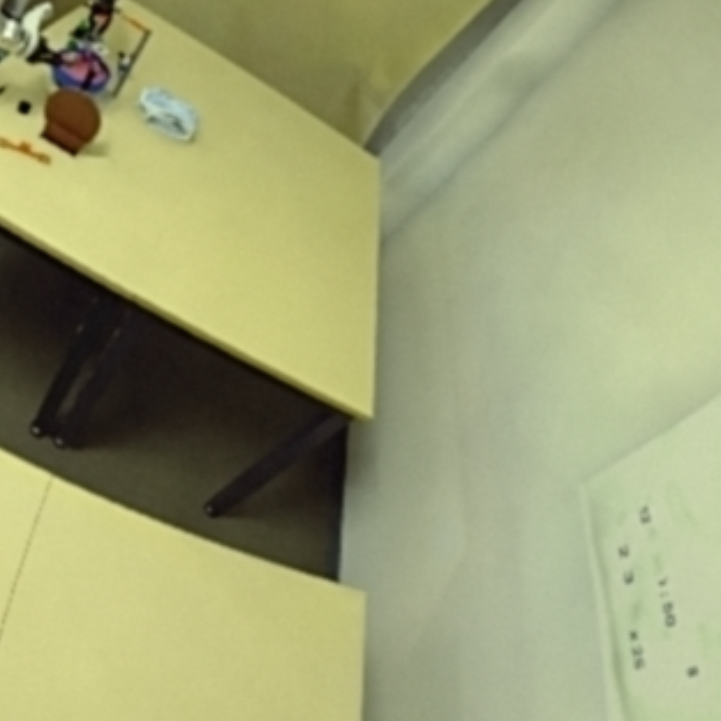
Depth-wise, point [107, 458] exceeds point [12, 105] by 57 centimetres.
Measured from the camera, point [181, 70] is 168 centimetres away.
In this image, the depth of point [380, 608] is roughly 171 centimetres.
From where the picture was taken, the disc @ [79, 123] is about 117 centimetres away.
